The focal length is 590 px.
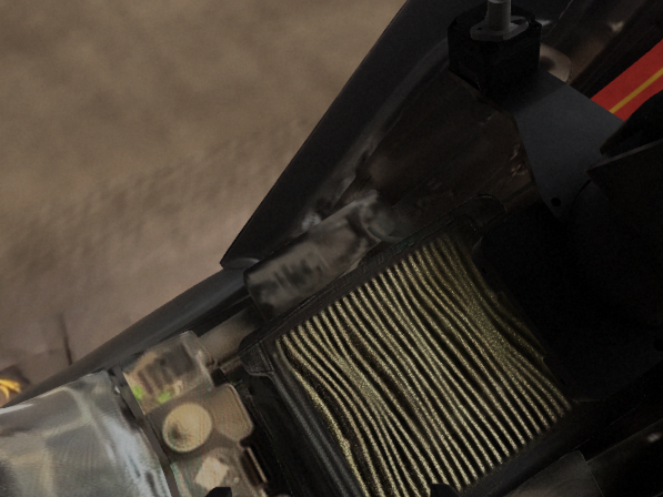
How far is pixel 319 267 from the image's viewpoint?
0.345 metres

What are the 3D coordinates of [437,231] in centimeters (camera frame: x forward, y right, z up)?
(31.8, 5.6, 0.9)

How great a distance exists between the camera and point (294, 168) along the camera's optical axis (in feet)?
1.319

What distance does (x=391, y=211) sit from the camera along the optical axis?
366 millimetres

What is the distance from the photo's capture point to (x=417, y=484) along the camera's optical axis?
0.277 meters

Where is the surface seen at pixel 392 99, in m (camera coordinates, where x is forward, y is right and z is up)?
(0.372, 0.038, 0.094)

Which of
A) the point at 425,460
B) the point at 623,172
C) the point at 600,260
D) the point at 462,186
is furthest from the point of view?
the point at 462,186

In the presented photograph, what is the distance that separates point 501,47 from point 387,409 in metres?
0.173

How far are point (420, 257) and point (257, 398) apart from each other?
0.455ft

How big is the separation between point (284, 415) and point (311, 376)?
77 mm

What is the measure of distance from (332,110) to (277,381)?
7.73 inches

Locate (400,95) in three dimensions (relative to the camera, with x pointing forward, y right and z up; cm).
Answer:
(36.9, 4.3, 9.5)

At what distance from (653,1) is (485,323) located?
200 millimetres

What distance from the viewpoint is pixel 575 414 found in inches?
11.08

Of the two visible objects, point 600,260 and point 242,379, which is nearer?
point 600,260

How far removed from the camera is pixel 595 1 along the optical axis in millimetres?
334

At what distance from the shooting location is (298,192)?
389 mm

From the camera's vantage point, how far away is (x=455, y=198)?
366 millimetres

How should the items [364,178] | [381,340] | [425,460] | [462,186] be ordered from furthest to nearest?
[364,178], [462,186], [381,340], [425,460]

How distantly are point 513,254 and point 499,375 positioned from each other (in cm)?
10.9

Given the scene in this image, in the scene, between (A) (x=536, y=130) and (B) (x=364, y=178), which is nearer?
(A) (x=536, y=130)

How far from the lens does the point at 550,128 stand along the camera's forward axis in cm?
21.2

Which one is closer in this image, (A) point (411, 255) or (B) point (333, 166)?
(A) point (411, 255)
